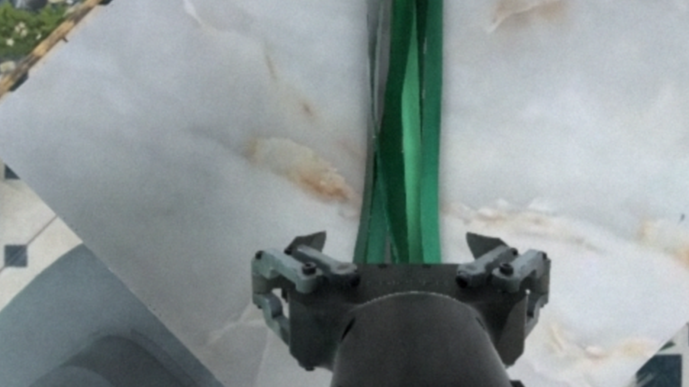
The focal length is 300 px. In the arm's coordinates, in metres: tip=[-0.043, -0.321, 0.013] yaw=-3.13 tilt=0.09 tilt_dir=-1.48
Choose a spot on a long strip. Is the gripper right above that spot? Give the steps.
Long strip: at (366, 207)
Where the gripper would land: (393, 220)
Gap right in the image: about -0.025 m
Gap up in the image: about 0.011 m
Image right, in the arm's axes = (cos(yaw), sin(yaw)) = (cos(-3.13), sin(-3.13)) = (-1.000, -0.012)
Image up, in the arm's axes = (-sin(yaw), cos(yaw)) = (0.012, -1.000)
Move = gap right * image right + gap up * image up = -0.025 * (-1.000, -0.012) + 0.011 * (0.012, -1.000) = (0.025, -0.011) m
Target = tip + move = (-0.043, -0.321) + (0.025, -0.011) = (-0.018, -0.332) m
Length of the move = sqrt(0.025^2 + (-0.011)^2) = 0.027 m
Lined up (within 0.02 m)? 0.027 >= 0.02, so no
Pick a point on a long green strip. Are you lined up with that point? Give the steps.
Long green strip: at (427, 219)
Where the gripper would land: (393, 220)
Gap right in the image: about 0.030 m
Gap up in the image: about 0.002 m
Image right, in the arm's axes = (cos(yaw), sin(yaw)) = (cos(-3.13), sin(-3.13)) = (-1.000, -0.012)
Image up, in the arm's axes = (-sin(yaw), cos(yaw)) = (0.012, -1.000)
Move = gap right * image right + gap up * image up = 0.030 * (-1.000, -0.012) + 0.002 * (0.012, -1.000) = (-0.030, -0.002) m
Target = tip + move = (-0.043, -0.321) + (-0.030, -0.002) = (-0.073, -0.323) m
Length of the move = sqrt((-0.030)^2 + (-0.002)^2) = 0.030 m
Lined up (within 0.02 m)? 0.030 >= 0.02, so no
